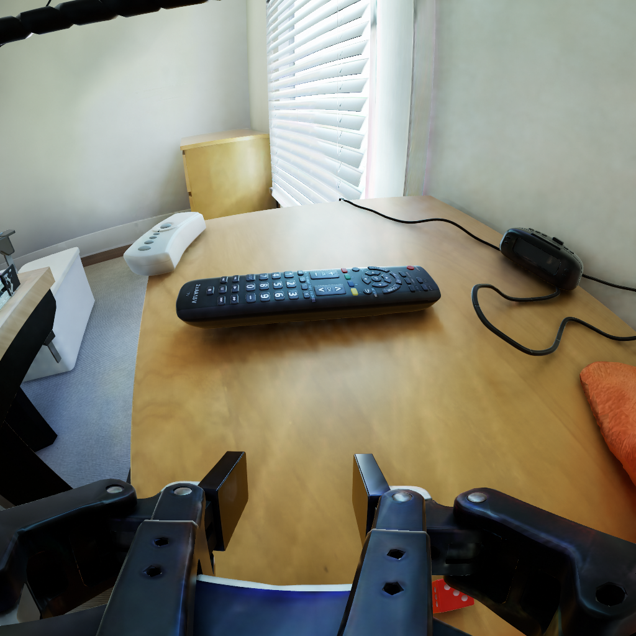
Prompt: In a straight line, how far is the white controller at (x=172, y=235) from the fingertips? Use a full sentence.
Response: The separation between the fingertips and the white controller at (x=172, y=235) measures 307 mm.

Prompt: Estimate the left/right move needed to align the gripper with the spot at pixel (x=600, y=299). Use a full sentence.
Response: The left/right gap between the gripper fingers and the spot at pixel (x=600, y=299) measures 365 mm to the right.

Prompt: You're looking through the wrist camera. How would you move to aim straight at the black remote control at (x=219, y=308)? Use a full sentence.
Response: Before approaching the black remote control at (x=219, y=308), the arm must first move 64 mm to the left and 76 mm up.

